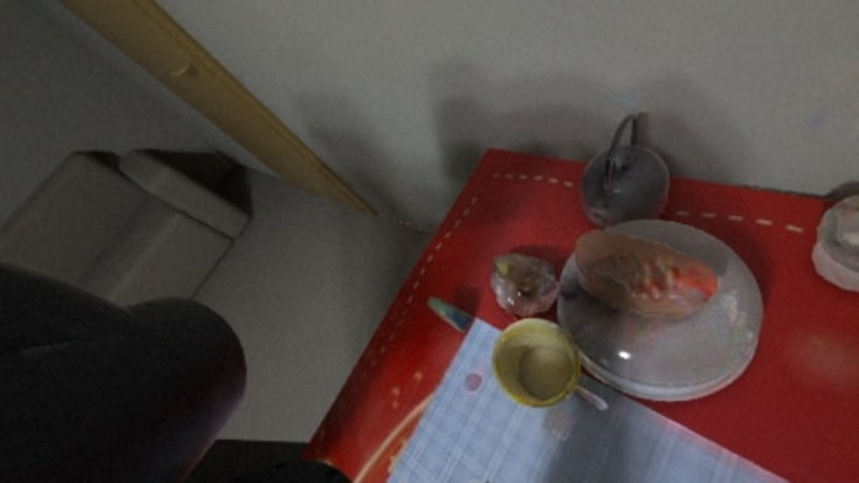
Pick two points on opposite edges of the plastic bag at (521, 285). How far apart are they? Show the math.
Actual size ~ 9.7 cm
Opposite edges: (495, 292), (555, 278)
Size in the image = sqrt((555 - 495)**2 + (292 - 278)**2) = 62 px
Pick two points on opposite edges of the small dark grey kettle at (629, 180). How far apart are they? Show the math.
Actual size ~ 12.0 cm
Opposite edges: (597, 155), (664, 207)
Size in the image = sqrt((664 - 597)**2 + (207 - 155)**2) = 85 px
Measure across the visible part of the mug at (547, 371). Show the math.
Actual size ~ 9.9 cm
Opposite edges: (505, 393), (579, 355)
Size in the image = sqrt((579 - 505)**2 + (393 - 355)**2) = 83 px
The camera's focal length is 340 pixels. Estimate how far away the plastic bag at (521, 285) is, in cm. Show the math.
Distance = focal length * actual size / size in the image = 340 * 9.7 / 62 = 53.2 cm
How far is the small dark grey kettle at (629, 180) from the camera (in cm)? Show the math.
Distance = focal length * actual size / size in the image = 340 * 12.0 / 85 = 48.0 cm
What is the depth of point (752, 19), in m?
0.33
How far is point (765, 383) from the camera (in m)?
0.38
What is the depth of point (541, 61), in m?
0.50
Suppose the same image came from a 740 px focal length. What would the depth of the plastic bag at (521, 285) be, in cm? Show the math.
Distance = focal length * actual size / size in the image = 740 * 9.7 / 62 = 115.8 cm
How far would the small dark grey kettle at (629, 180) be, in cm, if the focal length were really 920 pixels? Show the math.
Distance = focal length * actual size / size in the image = 920 * 12.0 / 85 = 129.9 cm
